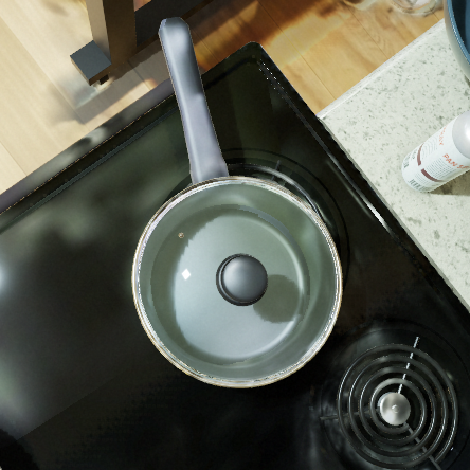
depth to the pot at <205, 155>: 70 centimetres
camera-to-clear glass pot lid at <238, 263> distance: 64 centimetres
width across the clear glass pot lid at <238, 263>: 20 centimetres
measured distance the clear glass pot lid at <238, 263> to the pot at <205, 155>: 12 centimetres
